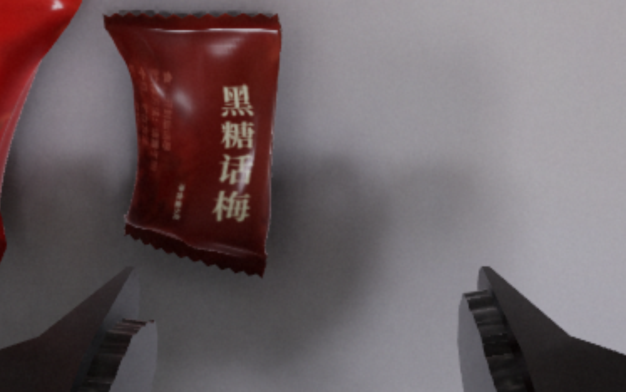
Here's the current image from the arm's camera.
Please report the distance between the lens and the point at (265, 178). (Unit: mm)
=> 211 millimeters.
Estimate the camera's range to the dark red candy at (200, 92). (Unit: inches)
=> 8.2 inches.
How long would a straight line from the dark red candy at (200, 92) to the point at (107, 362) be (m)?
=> 0.094 meters.
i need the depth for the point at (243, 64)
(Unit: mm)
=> 209 millimeters.
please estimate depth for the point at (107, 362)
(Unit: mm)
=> 123 millimeters.
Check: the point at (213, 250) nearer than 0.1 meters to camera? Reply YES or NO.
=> NO.
